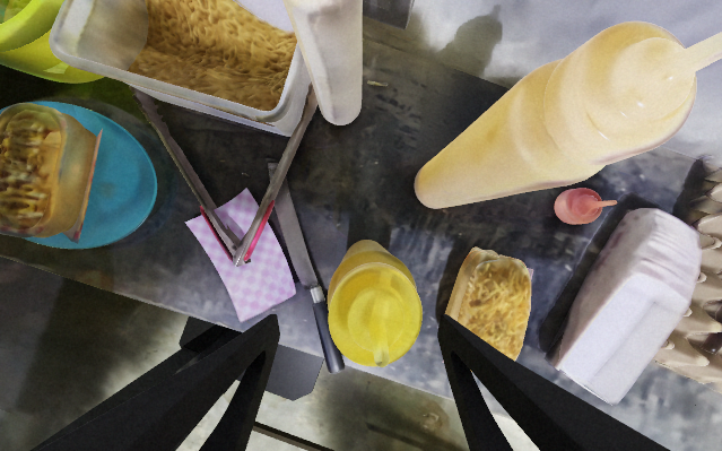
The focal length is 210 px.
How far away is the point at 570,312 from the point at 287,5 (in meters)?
0.49

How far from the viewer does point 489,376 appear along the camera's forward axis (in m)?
0.06

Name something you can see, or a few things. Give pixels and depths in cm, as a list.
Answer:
- orange sauce bottle (504,153): 12.8 cm
- white squeeze bottle (332,60): 19.2 cm
- white plastic tub (95,29): 24.4 cm

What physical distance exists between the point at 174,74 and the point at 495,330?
21.00 inches

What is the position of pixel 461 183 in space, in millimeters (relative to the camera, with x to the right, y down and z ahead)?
(90, -37, 188)

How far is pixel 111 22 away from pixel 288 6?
28.2 cm

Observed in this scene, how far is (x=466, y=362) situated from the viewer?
0.08 meters

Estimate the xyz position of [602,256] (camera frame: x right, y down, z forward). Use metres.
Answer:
(0.350, 0.045, 0.304)

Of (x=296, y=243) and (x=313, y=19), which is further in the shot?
(x=296, y=243)

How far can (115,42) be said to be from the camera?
262 mm

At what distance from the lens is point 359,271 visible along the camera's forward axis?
4.60 inches

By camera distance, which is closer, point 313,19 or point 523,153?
point 523,153

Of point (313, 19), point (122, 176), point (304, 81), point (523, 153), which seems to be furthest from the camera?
point (122, 176)

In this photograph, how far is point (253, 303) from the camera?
0.31m

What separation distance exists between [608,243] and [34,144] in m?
0.79

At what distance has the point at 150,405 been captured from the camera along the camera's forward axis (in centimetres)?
4.7

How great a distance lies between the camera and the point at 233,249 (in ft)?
0.96

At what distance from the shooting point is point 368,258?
141mm
